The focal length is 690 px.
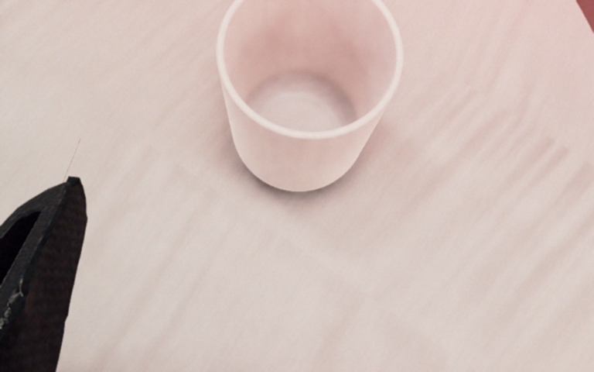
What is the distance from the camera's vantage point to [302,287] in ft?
1.154

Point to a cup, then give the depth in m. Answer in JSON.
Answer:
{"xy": [298, 60], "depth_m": 0.357}

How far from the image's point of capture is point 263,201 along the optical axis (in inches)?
14.29

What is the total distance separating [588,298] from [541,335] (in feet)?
0.107

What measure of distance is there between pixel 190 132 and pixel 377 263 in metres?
0.120

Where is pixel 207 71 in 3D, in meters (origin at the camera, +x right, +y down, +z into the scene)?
(-0.049, -0.063, 0.382)

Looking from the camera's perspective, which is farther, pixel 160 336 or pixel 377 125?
pixel 377 125

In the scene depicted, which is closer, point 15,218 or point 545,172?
point 15,218

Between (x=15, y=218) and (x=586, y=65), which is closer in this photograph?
(x=15, y=218)

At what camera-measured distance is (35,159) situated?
363 millimetres

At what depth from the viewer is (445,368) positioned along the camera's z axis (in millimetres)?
344

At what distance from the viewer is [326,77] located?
1.203 ft

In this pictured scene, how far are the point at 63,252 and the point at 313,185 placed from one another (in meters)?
0.236

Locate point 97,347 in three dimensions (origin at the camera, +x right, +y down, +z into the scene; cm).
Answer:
(-9.7, 7.8, 33.8)

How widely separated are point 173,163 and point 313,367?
0.417ft

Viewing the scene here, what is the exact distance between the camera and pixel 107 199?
0.359 m

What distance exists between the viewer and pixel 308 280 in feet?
1.157

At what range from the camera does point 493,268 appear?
36.0 cm
